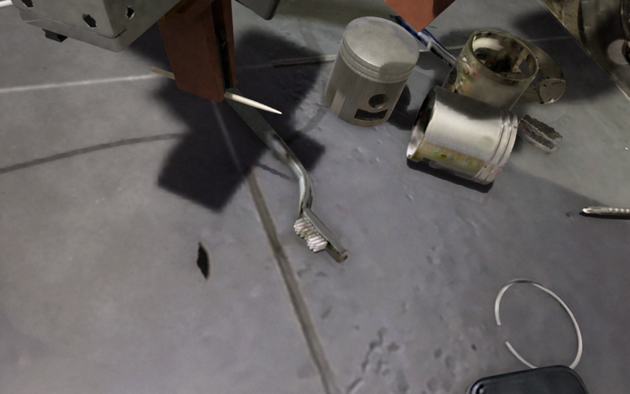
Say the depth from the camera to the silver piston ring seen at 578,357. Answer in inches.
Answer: About 13.0 in from the camera.
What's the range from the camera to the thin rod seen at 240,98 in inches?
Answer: Approximately 10.9 in.
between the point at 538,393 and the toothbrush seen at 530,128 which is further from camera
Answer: Farther: the toothbrush seen at 530,128
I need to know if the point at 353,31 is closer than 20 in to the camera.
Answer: yes
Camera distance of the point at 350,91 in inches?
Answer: 15.1 in, roughly.
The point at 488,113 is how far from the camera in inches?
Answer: Somewhere near 14.2 in.
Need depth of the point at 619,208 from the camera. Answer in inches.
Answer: Approximately 15.8 in.
